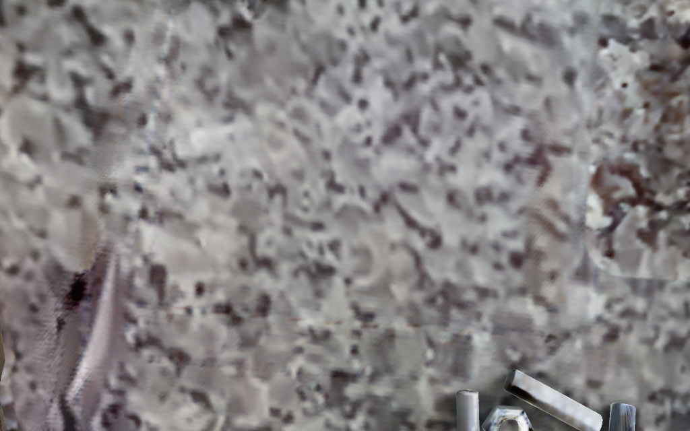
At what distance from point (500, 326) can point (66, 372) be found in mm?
131

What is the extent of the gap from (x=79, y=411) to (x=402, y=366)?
0.320 ft

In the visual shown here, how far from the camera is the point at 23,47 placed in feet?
0.756

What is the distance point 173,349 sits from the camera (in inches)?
9.03

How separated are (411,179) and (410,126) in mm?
16

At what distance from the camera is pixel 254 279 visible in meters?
0.230

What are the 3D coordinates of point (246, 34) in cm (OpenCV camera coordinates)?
(-3.0, -5.5, 23.2)

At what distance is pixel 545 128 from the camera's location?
23.3 centimetres

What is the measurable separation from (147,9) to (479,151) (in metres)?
0.109

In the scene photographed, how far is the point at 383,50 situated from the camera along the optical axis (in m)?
0.233

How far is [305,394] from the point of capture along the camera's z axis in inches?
9.05

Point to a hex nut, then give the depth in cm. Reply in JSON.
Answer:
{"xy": [496, 417], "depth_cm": 22.5}

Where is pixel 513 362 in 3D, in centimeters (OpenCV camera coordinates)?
(5.1, 4.5, 23.2)

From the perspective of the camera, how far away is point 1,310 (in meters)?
0.228

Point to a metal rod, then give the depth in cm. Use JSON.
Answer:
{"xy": [538, 392], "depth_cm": 22.4}

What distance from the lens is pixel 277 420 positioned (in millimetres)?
230
